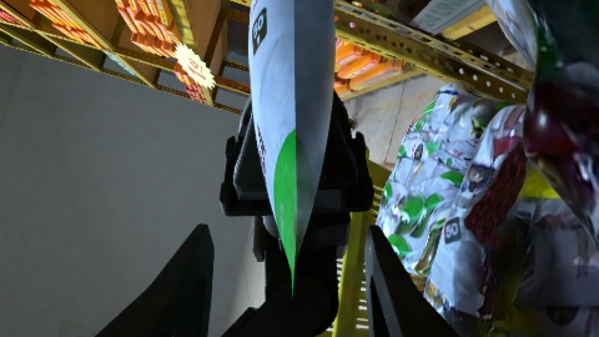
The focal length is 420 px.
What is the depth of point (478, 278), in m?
0.328
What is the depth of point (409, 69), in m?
0.622
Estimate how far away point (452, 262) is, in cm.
36.5
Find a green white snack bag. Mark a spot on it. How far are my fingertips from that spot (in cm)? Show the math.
Where the fingertips would meet: at (288, 237), depth ≈ 13.1 cm
Green white snack bag: at (283, 144), depth ≈ 12.4 cm
Forward = object depth - fingertip depth = 12.4 - 13.1 = -0.7 cm
Right of the fingertips ≈ -0.1 cm
Down from the fingertips ≈ -2.9 cm
Total distance = sqrt(forward^2 + right^2 + down^2) = sqrt((-0.7)^2 + (-0.1)^2 + (-2.9)^2) = 3.0 cm
